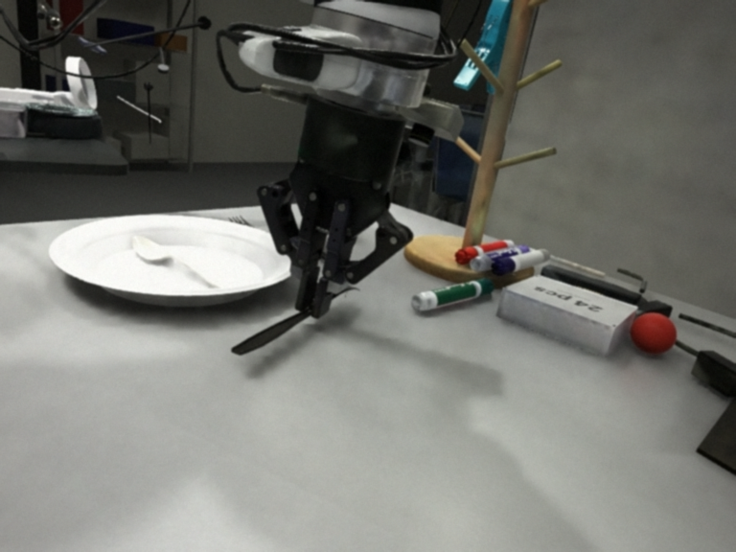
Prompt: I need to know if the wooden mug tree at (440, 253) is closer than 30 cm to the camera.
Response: no

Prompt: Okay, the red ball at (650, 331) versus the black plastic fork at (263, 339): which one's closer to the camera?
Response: The black plastic fork is closer to the camera.

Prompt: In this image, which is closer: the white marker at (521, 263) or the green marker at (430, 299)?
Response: The green marker, it seems.

